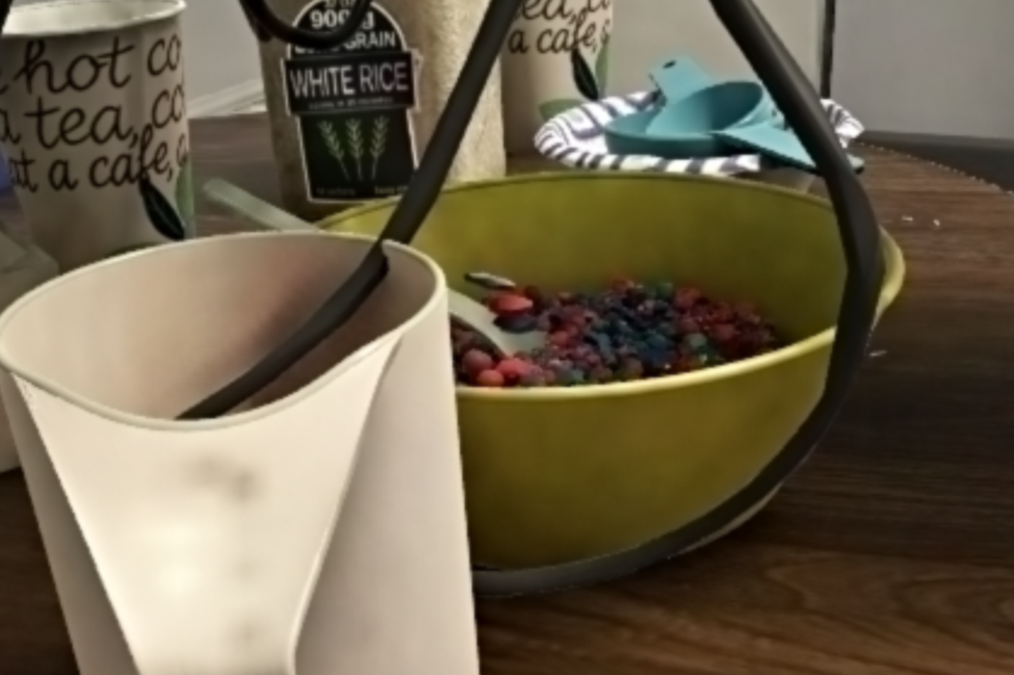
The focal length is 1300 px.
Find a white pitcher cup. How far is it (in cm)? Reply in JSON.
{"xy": [284, 538], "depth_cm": 19.2}
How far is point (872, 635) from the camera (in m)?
0.30
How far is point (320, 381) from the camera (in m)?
0.20
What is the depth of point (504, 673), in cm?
30.2
